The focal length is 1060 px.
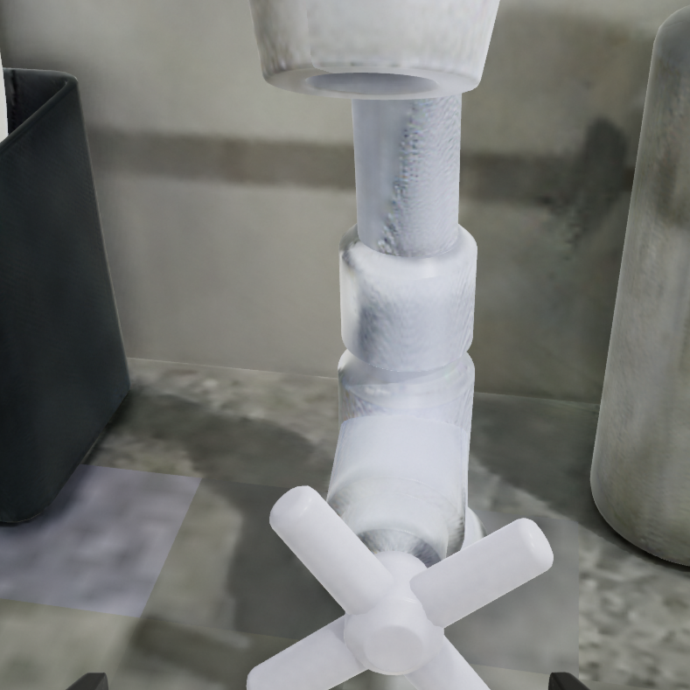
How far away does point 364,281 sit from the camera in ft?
0.645

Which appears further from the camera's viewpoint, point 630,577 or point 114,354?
point 114,354

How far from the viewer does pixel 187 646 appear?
0.229 m

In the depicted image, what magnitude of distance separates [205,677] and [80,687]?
0.262ft

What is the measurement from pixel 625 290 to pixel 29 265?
13.3 centimetres

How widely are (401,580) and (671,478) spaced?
0.272ft

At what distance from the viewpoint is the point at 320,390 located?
0.307m

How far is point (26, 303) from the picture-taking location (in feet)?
0.789

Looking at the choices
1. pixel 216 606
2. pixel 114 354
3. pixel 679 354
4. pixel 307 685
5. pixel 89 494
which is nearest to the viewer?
pixel 307 685

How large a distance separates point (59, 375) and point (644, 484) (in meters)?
0.141

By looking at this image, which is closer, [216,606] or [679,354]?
[679,354]

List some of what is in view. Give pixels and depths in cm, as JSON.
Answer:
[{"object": "white faucet handle", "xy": [387, 642], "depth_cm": 17.5}]

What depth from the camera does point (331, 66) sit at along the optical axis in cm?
7.5

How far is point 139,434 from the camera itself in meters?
0.291

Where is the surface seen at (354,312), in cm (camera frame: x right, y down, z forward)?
(0.2, -0.6, 20.3)

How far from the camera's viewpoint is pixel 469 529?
0.245 m

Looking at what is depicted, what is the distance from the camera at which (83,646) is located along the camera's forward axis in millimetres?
229

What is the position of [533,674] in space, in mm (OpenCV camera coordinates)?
(40, 69, 222)
